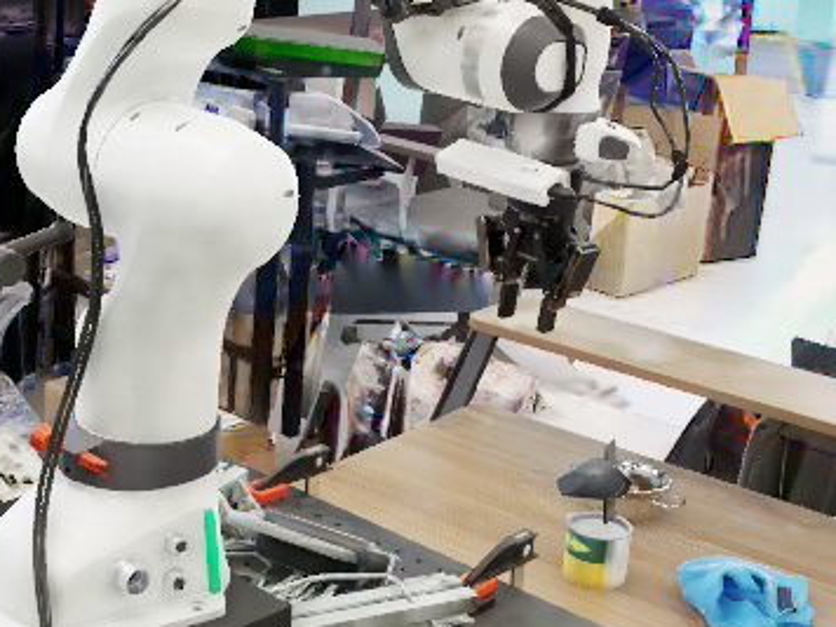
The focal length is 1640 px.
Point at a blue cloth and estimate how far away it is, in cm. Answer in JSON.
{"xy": [733, 604], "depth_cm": 159.5}
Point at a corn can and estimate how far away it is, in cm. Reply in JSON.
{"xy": [609, 574], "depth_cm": 164.9}
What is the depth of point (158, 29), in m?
1.139
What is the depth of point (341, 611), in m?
1.332
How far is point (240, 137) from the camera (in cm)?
113.0
